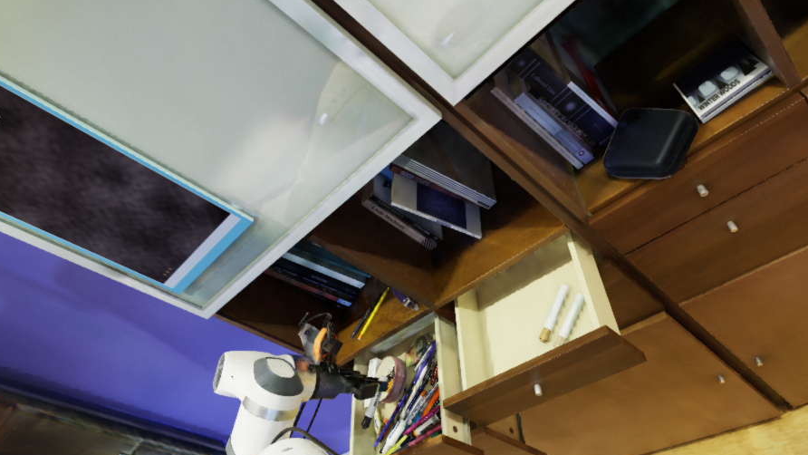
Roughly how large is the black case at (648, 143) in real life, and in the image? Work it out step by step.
Real span ≈ 12.7 cm
Edge pixels: (609, 142), (690, 145)
Apparent span = √((690 - 609)² + (145 - 142)²) = 81 px
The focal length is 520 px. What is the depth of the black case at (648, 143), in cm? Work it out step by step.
Depth = focal length · real span / apparent span = 520 · 12.7 / 81 = 81.5 cm
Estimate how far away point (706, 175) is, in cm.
83.9
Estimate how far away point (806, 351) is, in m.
1.232
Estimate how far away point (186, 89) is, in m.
0.726
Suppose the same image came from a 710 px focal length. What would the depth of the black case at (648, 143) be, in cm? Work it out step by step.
Depth = focal length · real span / apparent span = 710 · 12.7 / 81 = 111.3 cm
